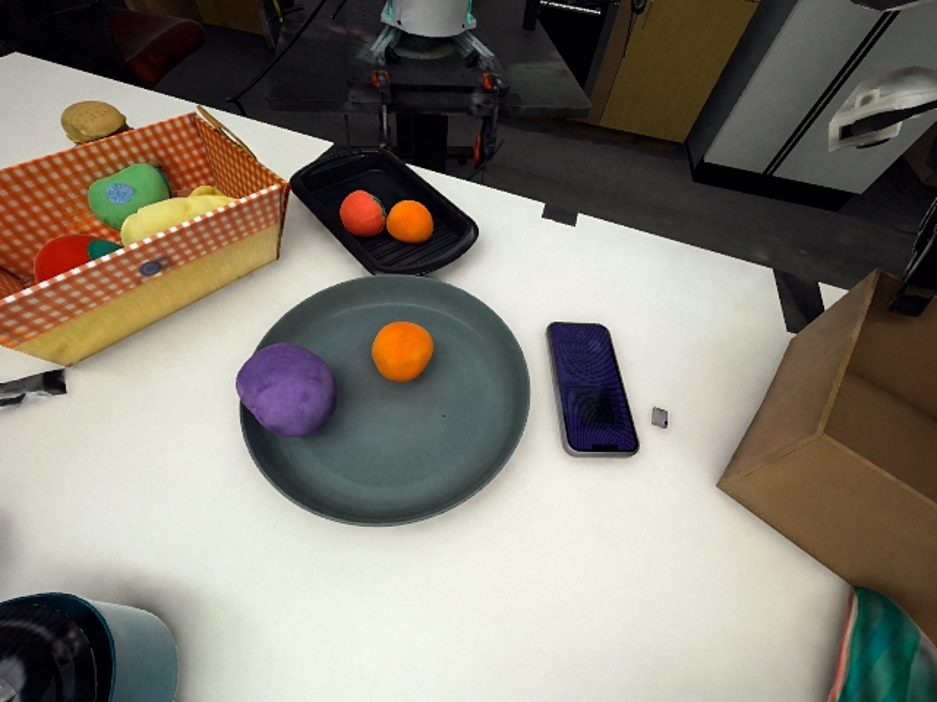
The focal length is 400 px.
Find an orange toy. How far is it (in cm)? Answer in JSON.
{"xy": [409, 353], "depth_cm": 35.5}
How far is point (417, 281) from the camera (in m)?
0.42
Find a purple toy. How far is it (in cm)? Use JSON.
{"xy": [281, 402], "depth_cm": 30.1}
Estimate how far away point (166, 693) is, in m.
0.24
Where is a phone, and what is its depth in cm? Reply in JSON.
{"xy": [581, 423], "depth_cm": 37.1}
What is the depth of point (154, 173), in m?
0.42
